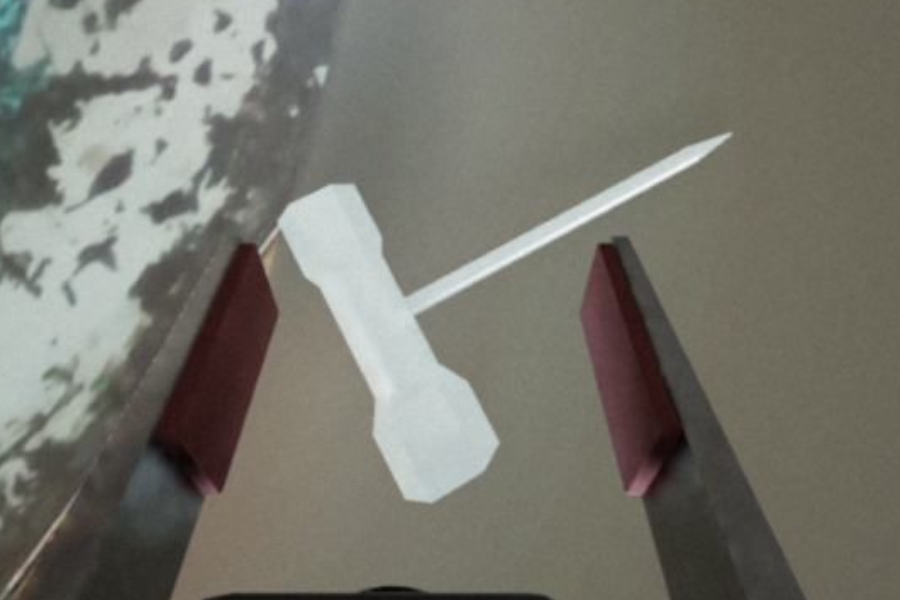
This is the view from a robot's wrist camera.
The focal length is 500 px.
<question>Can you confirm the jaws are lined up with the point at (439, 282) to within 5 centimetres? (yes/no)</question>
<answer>yes</answer>
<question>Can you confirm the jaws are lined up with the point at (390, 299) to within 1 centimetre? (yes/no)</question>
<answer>no</answer>
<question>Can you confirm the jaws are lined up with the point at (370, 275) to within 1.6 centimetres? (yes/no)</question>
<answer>no</answer>
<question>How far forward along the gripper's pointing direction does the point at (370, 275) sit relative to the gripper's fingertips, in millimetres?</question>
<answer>23 millimetres</answer>
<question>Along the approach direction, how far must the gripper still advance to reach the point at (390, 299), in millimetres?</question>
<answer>19 millimetres</answer>
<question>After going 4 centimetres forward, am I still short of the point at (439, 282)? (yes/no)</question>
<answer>no</answer>
